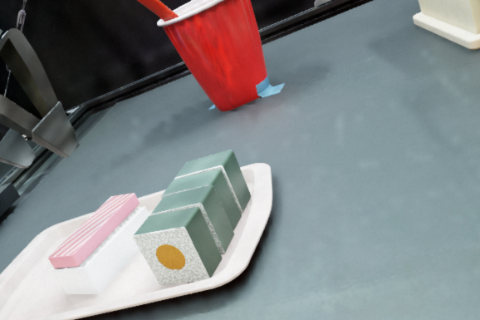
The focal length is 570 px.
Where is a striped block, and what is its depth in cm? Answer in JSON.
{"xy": [122, 209], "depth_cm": 39.9}
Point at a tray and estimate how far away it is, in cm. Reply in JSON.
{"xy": [31, 290], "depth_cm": 42.4}
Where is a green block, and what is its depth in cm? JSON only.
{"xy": [214, 176], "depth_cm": 35.7}
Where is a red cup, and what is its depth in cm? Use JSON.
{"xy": [232, 73], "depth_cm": 58.5}
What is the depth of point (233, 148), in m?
0.507
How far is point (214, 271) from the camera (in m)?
0.331
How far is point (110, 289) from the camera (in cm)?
37.0
